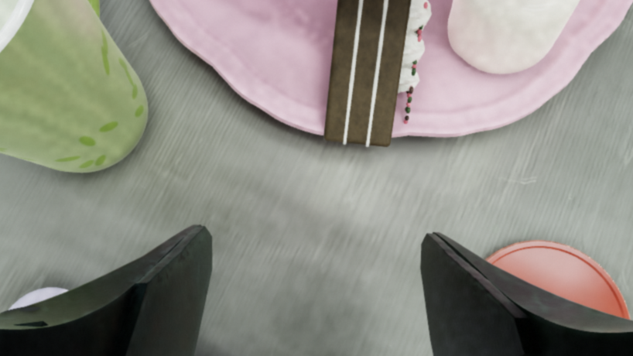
<question>how far forward must the claw go to be level with point 127,152
(in inches) Digits only.</question>
<answer>2.7</answer>
<question>What is the remaining forward travel for the fingers to reach point 32,214? (in inches) Digits only.</question>
<answer>1.7</answer>
<question>how much left or right till im lined up with point 127,152
(in inches) Digits only. Count right as positive.</question>
<answer>-3.7</answer>
<question>By how much, and which way, is point 32,214 off to the side of the gripper? (in inches) Digits only. Use signs: + is right.</question>
<answer>-5.5</answer>
